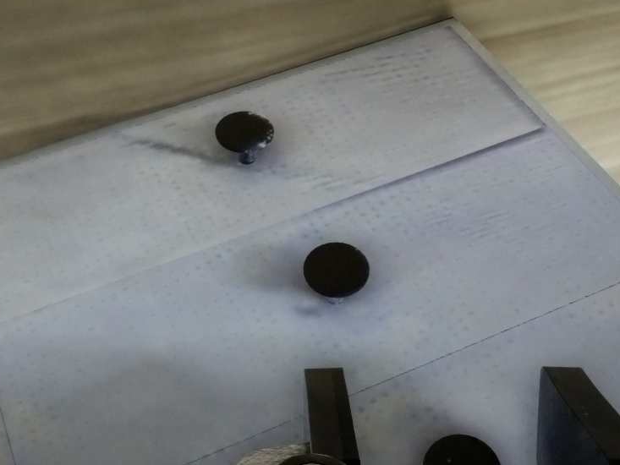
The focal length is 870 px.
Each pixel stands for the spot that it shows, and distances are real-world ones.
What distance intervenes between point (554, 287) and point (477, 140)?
0.169 ft

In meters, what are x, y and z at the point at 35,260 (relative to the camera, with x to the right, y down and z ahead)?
(-0.068, 0.007, 0.215)

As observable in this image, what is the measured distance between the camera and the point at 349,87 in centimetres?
25.6

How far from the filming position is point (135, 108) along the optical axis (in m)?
0.247

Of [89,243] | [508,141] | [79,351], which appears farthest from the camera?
[508,141]

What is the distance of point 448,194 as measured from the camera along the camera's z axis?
22.8 centimetres

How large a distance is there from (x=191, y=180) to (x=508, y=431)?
0.104 metres

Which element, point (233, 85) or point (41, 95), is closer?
point (41, 95)

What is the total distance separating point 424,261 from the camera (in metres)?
0.214

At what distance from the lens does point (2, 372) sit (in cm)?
19.4

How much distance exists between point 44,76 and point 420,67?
0.109 meters

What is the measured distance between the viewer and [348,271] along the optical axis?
19.7 centimetres

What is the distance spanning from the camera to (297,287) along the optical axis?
0.209m

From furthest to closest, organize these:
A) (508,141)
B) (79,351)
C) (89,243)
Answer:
(508,141)
(89,243)
(79,351)

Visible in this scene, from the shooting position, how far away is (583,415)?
14.4cm

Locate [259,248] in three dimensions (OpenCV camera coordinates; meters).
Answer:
(-0.013, 0.004, 0.217)

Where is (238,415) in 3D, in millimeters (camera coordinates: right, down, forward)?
(-15, 39, 187)

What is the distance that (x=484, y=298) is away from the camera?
0.678ft

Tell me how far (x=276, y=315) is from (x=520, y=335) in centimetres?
5.6

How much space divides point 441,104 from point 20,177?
0.391ft

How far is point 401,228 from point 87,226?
8.0cm

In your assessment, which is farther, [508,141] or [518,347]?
[508,141]

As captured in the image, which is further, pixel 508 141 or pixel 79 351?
pixel 508 141
